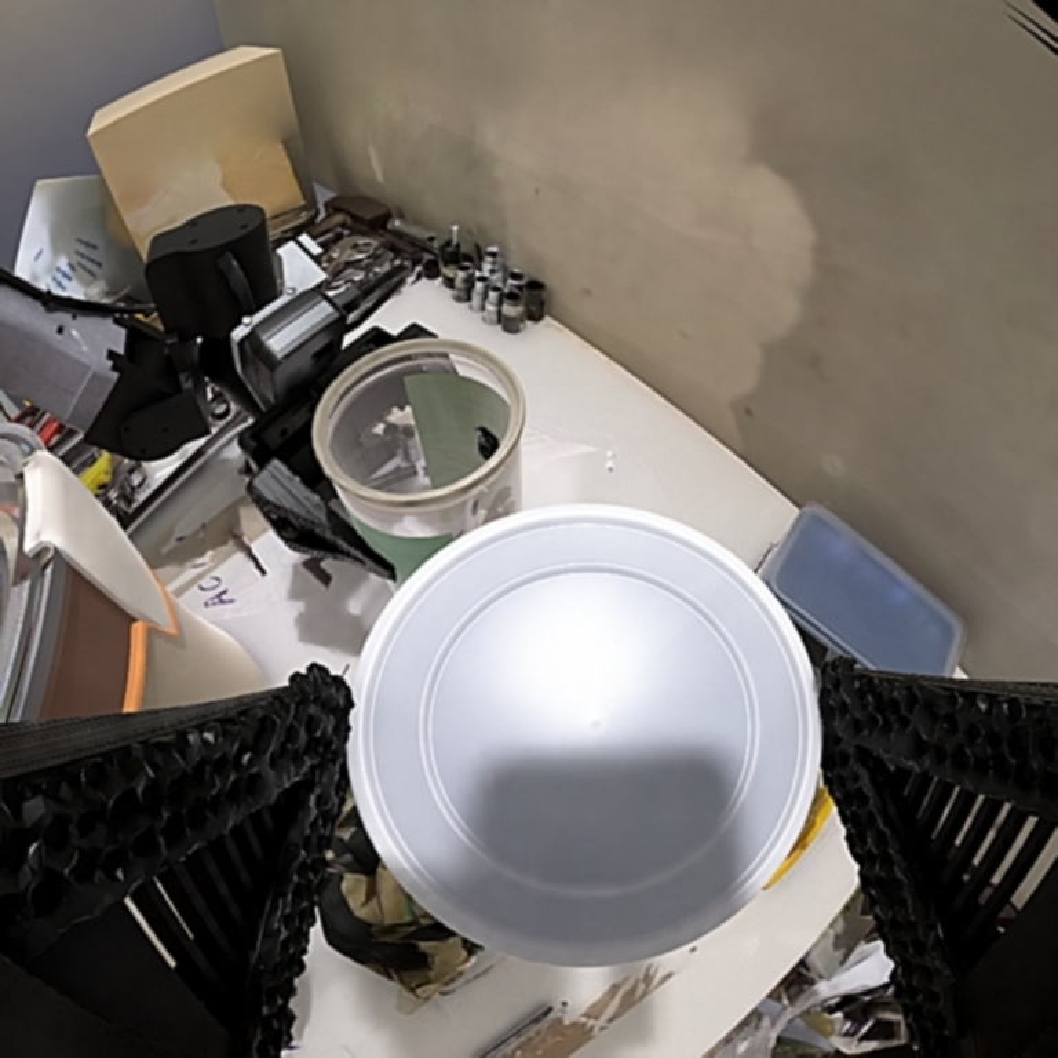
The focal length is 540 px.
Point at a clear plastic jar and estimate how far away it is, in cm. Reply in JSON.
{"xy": [415, 423], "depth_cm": 26.8}
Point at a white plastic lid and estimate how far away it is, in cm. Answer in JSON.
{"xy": [557, 666], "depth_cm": 9.3}
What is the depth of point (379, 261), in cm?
53.2
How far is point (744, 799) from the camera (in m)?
0.080
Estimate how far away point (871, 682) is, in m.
0.073
